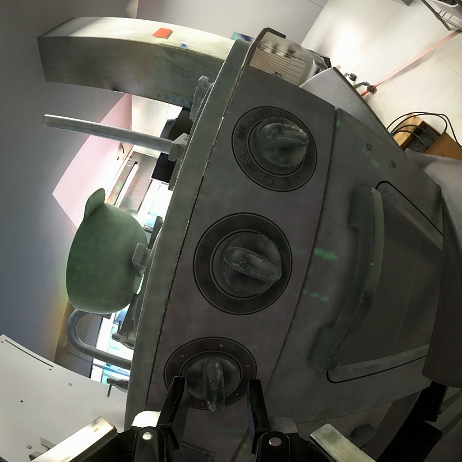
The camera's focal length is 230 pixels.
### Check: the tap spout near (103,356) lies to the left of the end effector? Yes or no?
yes

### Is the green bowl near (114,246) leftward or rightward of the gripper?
left

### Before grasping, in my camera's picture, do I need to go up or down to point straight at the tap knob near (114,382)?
down

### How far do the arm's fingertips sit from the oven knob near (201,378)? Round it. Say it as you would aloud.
one centimetre

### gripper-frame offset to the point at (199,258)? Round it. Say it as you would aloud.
left by one centimetre, then up by seven centimetres, then forward by two centimetres

